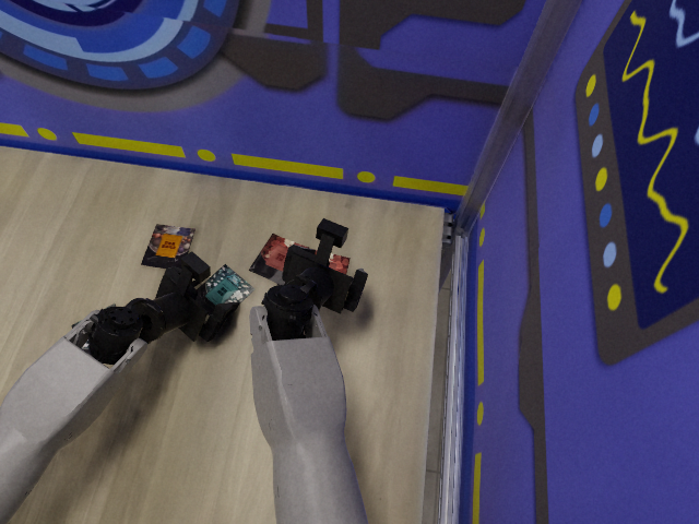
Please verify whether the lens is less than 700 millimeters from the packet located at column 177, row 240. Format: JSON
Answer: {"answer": false}
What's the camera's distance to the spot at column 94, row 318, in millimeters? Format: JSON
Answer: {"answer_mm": 701}
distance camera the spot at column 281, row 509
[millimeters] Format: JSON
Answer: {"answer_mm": 572}
